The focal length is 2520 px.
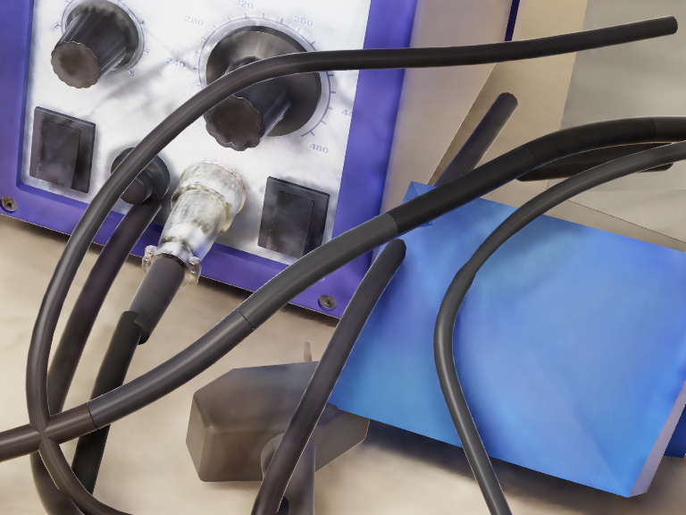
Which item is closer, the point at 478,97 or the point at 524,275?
the point at 524,275

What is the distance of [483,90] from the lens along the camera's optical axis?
705 millimetres

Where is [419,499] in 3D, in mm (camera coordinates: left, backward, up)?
(-17, -562, -54)

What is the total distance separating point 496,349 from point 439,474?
0.122ft

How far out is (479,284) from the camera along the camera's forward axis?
1.811ft

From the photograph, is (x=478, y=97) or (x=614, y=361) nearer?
(x=614, y=361)

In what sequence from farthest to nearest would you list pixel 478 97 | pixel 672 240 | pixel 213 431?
pixel 478 97
pixel 672 240
pixel 213 431

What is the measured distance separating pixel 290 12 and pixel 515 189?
12.5cm

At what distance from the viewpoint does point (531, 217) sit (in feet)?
1.833

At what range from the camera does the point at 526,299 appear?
553 millimetres

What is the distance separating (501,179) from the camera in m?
0.548

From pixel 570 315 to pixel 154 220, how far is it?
0.110m

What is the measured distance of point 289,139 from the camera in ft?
1.905

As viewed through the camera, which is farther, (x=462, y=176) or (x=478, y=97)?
(x=478, y=97)

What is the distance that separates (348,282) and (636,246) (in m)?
0.071

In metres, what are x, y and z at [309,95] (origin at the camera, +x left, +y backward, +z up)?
(0.008, -0.568, 0.037)

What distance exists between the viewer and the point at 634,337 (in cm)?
55.5

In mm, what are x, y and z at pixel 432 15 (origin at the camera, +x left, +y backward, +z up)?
(-21, -584, 56)

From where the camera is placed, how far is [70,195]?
609 millimetres

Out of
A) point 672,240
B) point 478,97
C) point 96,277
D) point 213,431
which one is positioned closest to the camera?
point 213,431

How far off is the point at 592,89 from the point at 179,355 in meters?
0.170

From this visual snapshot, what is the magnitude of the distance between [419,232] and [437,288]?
0.013 m

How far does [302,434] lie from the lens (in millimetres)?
530
